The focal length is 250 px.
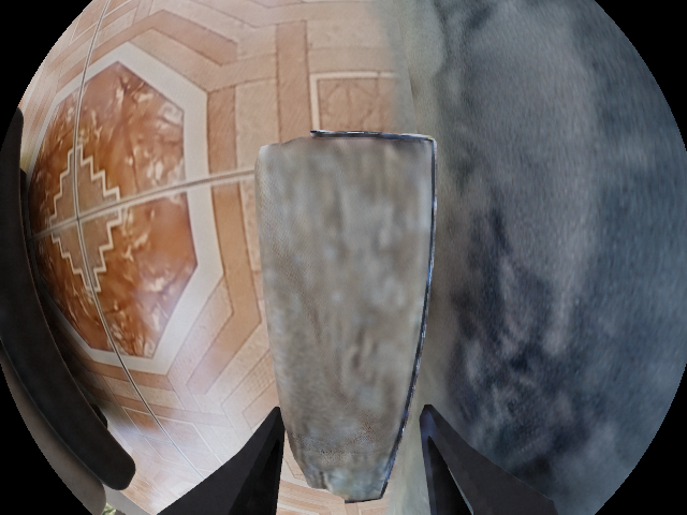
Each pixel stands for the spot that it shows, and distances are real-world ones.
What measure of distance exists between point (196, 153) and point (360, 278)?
150 mm

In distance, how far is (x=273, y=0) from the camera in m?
0.110

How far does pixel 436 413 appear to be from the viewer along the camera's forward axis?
0.286 feet

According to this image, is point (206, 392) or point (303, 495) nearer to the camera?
point (206, 392)

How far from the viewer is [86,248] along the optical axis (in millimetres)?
143

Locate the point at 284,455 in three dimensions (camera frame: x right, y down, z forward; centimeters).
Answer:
(-6.7, 22.8, 21.6)

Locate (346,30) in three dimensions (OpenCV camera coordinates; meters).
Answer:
(0.002, -0.160, 0.123)

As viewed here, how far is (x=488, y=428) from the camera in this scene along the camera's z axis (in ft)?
0.287

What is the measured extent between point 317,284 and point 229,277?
123mm

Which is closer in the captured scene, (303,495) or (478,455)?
(478,455)

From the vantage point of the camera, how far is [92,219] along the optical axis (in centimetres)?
13.8

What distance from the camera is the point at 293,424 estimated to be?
75mm

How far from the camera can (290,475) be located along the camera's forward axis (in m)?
0.230

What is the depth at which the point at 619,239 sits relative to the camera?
0.106 feet

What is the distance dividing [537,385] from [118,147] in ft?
0.965

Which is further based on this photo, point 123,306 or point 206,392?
point 206,392

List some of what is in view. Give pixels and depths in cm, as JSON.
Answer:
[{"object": "grey block", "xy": [311, 230], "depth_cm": 5.8}]

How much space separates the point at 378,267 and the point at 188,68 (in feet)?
0.650
